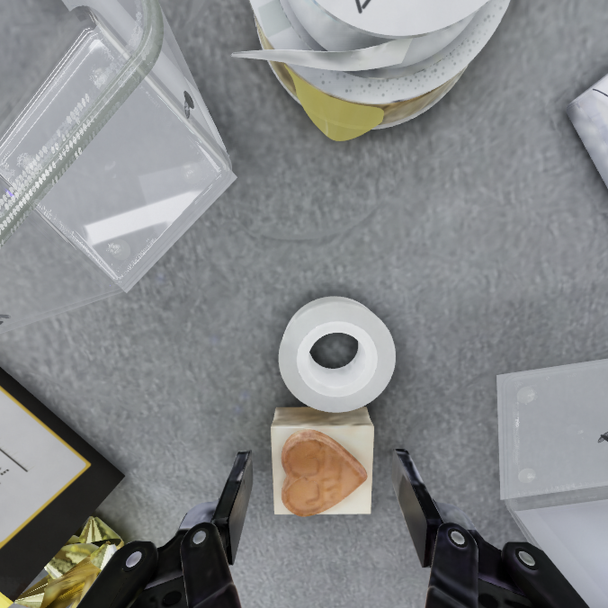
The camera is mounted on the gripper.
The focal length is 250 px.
Question: Which is the closer of the two, the ribbon spool at (353, 111) or the cream block at (339, 478)?
Answer: ribbon spool

Question: which is nearer, the surface at (316, 449) or the surface at (316, 71)
Answer: surface at (316, 71)

Question: Am I right that the surface at (284, 176) is closer to the camera than the surface at (433, 496), or not? True or false?
Answer: true

Question: What's the camera's distance to the surface at (580, 160)? Report lengths in cm. Leave out the unit.
Answer: 11.4

Question: What depth does the camera see the surface at (602, 96) at? Report lengths in cm. Leave out the unit.
Answer: 9.7

Question: Estimate the real-world distance between the ribbon spool at (353, 111) and the cream block at (339, 478). Report lengths in cm. Leave out the unit.
Answer: 16.4

